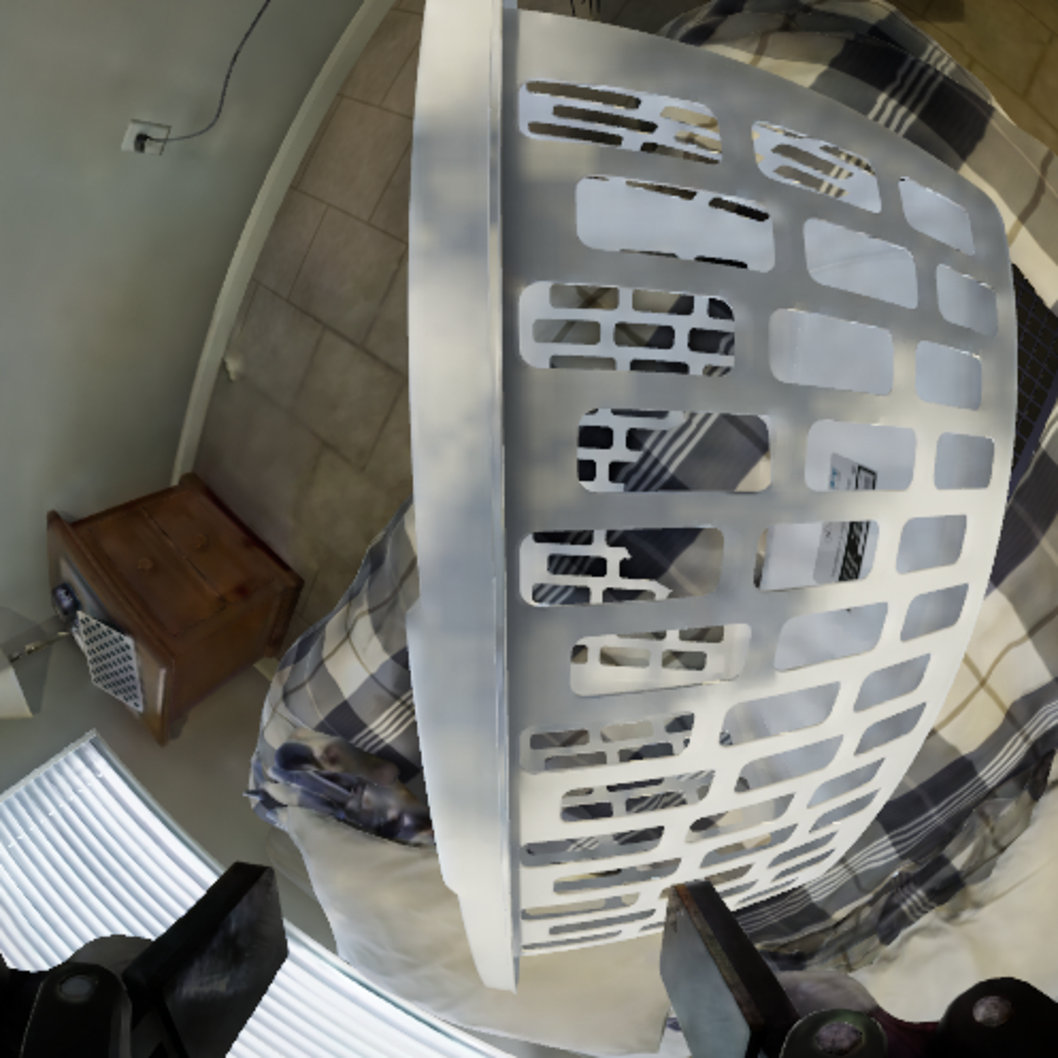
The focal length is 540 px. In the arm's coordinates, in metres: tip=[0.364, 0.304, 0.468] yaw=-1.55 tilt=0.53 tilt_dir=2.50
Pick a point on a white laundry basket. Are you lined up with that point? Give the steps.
White laundry basket: at (867, 514)
Spot straight below the gripper: (676, 449)
Offset right in the picture ~ 0.087 m
Offset up in the picture ~ 0.043 m (measured parallel to the ground, though from here the point appears below the landing spot)
Picture right, in the arm's axes = (cos(yaw), sin(yaw)) = (cos(-1.55), sin(-1.55)) = (0.021, -1.000)
Picture up, in the arm's axes = (-sin(yaw), cos(yaw)) = (1.000, 0.021)
Move = offset right * picture right + offset up * picture up = 0.087 * (0.021, -1.000) + 0.043 * (1.000, 0.021) = (0.045, -0.086) m
Goal = tip + move = (0.364, 0.304) + (0.045, -0.086) = (0.409, 0.218) m
Distance to move = sqrt(0.045**2 + (-0.086)**2) = 0.097 m
Lined up (within 0.02 m)? 0.097 >= 0.02, so no
